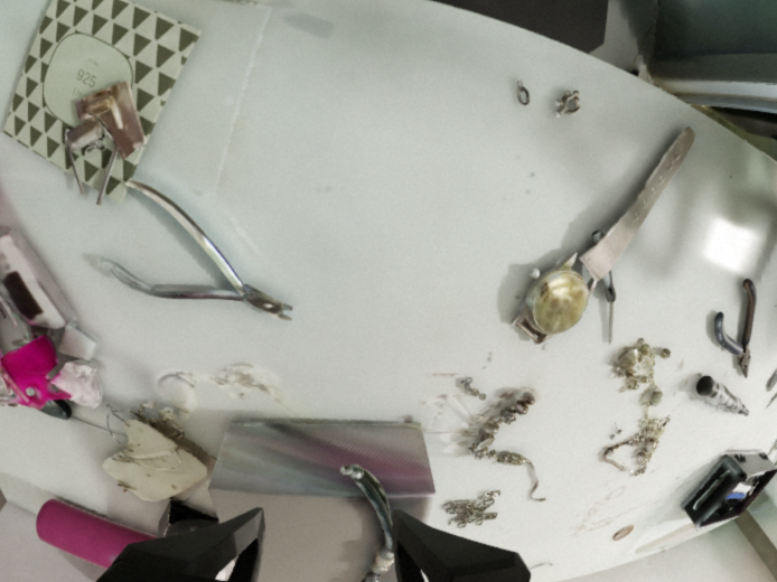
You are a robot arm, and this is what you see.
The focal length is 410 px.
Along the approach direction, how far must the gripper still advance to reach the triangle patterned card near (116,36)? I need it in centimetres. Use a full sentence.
The approach-axis offset between the TCP and the triangle patterned card near (116,36) is 0.9 centimetres.
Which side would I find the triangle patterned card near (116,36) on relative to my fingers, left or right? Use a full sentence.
In this image, the triangle patterned card near (116,36) sits on the gripper's left.
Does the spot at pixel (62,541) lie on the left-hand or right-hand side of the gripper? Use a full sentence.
To bring the tool in line with the spot at pixel (62,541), nudge it left.
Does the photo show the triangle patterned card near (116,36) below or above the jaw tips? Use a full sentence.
In the photo, the triangle patterned card near (116,36) is above the jaw tips.
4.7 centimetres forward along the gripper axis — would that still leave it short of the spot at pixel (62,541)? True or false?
true
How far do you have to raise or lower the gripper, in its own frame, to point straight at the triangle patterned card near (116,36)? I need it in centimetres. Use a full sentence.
The up/down move of the end effector in its own frame that lines it up with the triangle patterned card near (116,36) is 21.2 centimetres up.
